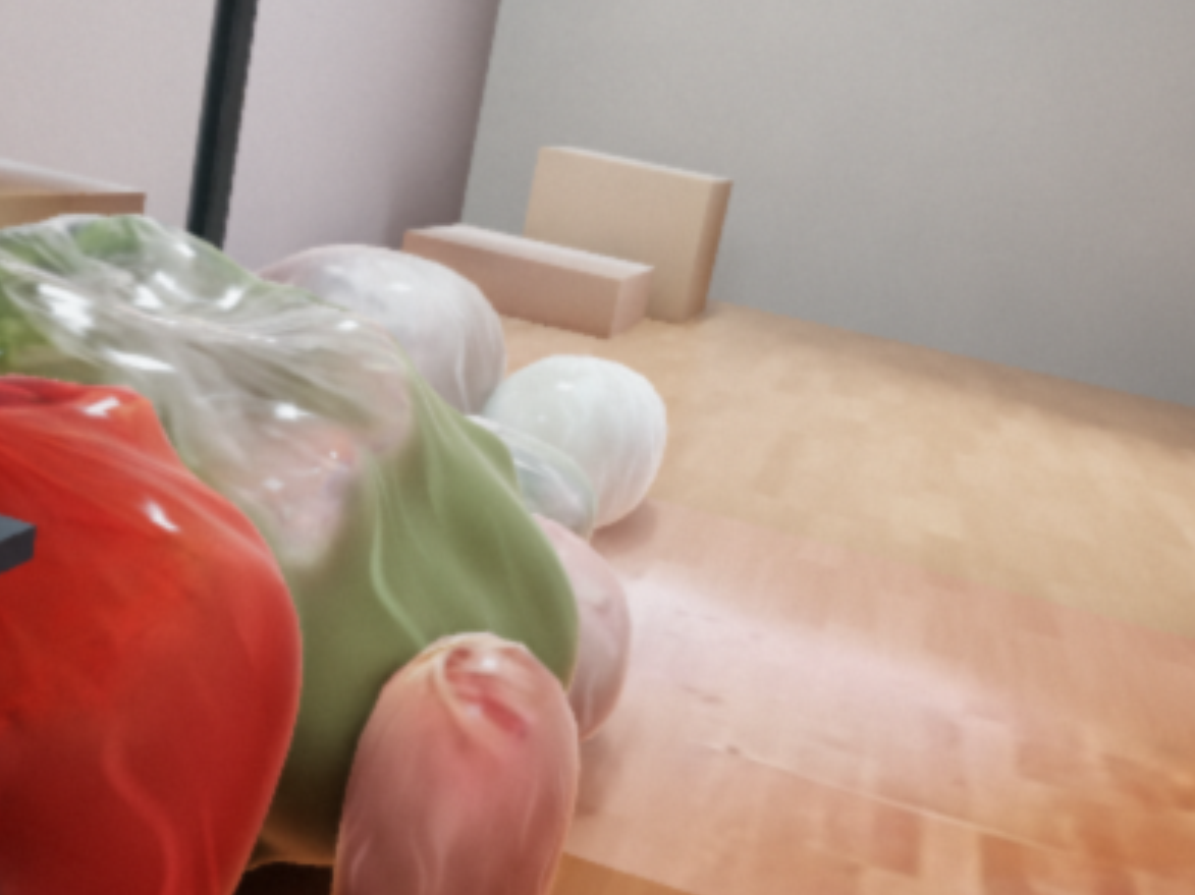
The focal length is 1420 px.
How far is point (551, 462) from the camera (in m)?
1.80
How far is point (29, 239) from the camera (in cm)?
107.6
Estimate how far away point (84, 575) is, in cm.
71.4
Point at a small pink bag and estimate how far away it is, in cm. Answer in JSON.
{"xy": [478, 752], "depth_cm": 85.3}
